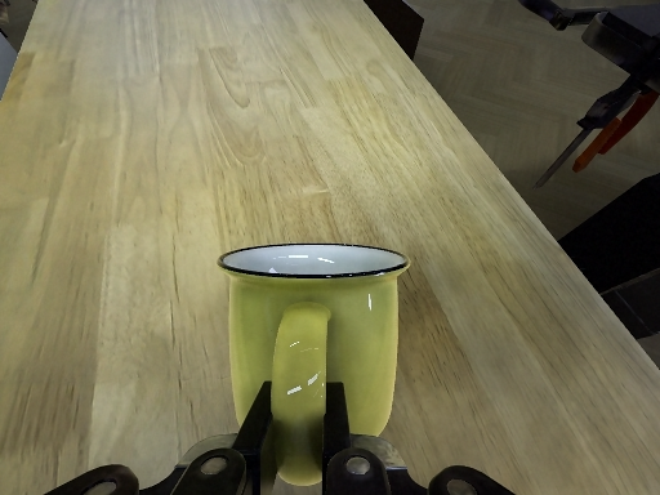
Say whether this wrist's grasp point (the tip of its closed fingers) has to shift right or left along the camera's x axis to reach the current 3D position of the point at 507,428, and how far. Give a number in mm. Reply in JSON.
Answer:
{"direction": "right", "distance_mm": 127}

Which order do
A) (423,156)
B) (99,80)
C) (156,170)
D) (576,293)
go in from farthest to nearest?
(99,80) → (423,156) → (156,170) → (576,293)

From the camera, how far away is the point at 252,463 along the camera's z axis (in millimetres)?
66

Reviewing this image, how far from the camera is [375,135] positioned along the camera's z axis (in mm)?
335

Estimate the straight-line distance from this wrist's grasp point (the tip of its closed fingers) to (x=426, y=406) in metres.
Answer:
0.132

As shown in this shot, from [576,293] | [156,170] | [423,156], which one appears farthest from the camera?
[423,156]

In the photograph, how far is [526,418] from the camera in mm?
198

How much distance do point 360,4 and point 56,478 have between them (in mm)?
682

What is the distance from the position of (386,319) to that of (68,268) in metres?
0.259

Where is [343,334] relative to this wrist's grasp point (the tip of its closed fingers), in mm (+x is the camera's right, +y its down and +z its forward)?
(14, -23, 12)

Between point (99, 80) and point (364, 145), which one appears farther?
point (99, 80)

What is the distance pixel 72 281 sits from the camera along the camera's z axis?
0.754 feet

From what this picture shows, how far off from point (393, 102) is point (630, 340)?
33.1 cm

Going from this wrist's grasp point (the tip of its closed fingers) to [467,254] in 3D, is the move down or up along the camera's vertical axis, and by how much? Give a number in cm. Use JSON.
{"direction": "up", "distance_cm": 5.1}

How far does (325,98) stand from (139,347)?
1.080 ft

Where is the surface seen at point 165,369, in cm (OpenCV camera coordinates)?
(-11.4, 8.4, 20.2)

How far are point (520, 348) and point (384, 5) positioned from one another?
158.4 cm

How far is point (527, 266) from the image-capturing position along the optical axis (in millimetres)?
258

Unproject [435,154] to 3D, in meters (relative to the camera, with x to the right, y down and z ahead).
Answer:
(0.117, -0.104, 0.325)

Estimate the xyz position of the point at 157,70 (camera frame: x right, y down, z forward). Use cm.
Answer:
(-22.3, -23.0, 37.7)

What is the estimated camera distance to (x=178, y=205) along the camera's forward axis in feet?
0.891

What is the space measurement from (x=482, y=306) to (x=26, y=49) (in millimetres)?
629

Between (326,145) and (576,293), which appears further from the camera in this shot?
(326,145)

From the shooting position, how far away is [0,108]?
326mm

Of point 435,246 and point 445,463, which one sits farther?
point 435,246

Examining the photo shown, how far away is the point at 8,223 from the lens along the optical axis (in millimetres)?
253

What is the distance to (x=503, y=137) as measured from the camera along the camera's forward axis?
4.676 feet
